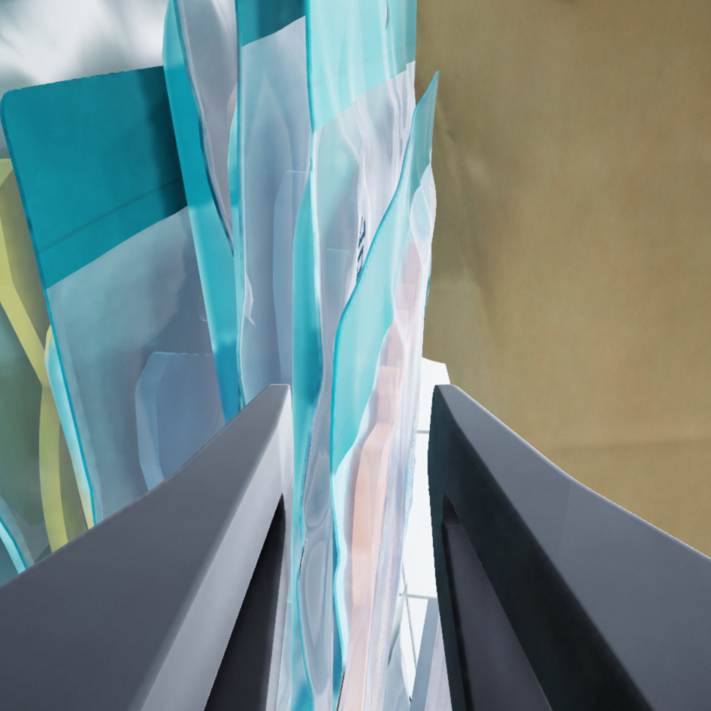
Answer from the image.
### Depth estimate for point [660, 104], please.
27.8 cm.

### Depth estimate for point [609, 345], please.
32.0 cm.

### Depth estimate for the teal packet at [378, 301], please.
13.8 cm.

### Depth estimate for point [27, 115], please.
10.1 cm.

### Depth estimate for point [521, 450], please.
6.7 cm.

